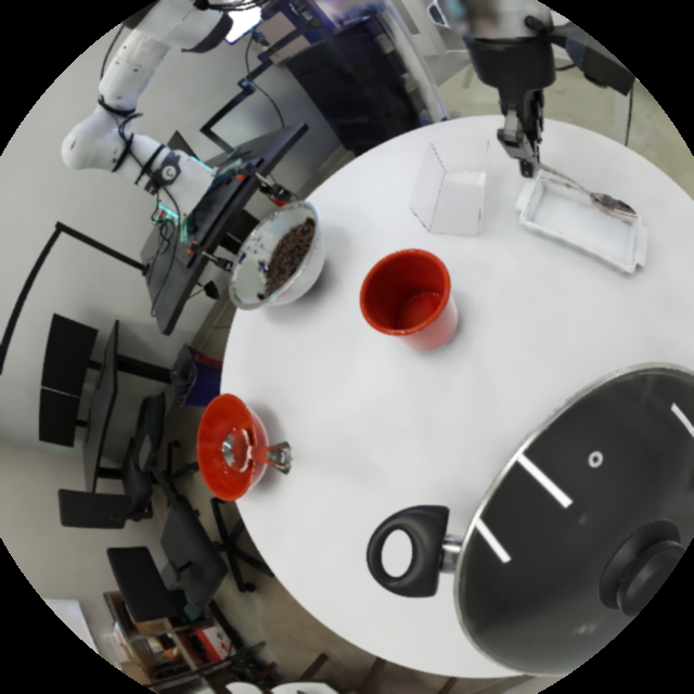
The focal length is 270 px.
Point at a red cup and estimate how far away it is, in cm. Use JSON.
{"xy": [398, 292], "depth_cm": 31.2}
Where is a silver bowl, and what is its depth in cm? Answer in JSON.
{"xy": [246, 278], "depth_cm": 45.3}
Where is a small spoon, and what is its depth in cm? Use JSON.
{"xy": [626, 215], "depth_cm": 16.2}
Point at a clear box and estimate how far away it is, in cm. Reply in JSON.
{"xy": [452, 177], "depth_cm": 34.9}
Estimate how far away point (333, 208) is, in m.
0.468
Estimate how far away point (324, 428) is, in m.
0.343
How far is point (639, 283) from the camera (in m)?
0.176
